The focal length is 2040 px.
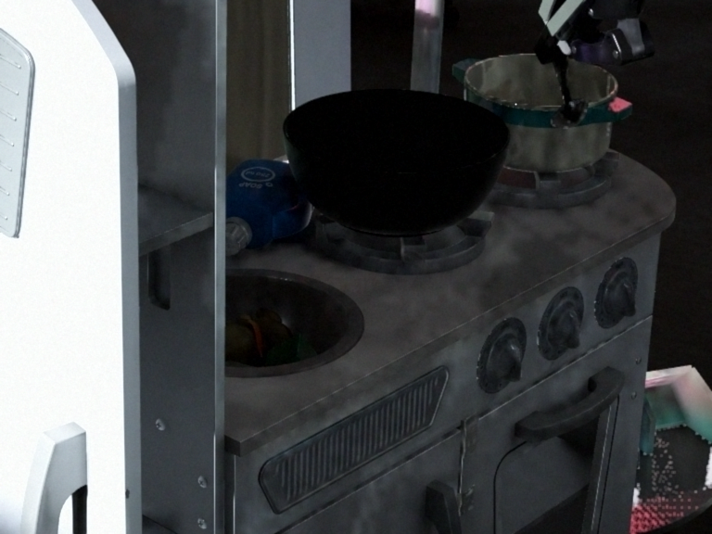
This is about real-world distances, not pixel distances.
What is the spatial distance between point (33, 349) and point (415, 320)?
1.947ft

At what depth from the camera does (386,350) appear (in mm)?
1407

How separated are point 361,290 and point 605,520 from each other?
365 mm

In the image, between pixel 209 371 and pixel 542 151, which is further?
pixel 542 151

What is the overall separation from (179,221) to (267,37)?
1111 millimetres

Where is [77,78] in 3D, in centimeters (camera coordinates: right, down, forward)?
(-10.9, -7.4, 79.7)

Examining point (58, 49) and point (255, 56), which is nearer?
point (58, 49)

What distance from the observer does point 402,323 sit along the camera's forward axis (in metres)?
1.446

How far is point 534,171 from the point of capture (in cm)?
162.6

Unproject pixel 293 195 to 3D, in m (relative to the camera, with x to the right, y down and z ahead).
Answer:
(-0.048, -0.055, 1.573)

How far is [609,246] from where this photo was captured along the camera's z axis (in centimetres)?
157.5

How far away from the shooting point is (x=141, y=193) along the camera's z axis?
1245 mm

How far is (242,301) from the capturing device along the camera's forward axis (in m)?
1.509

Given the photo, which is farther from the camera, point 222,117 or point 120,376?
point 222,117

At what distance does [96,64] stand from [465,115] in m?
0.827

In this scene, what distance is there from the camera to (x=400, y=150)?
161.0 centimetres

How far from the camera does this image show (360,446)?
1.402 metres
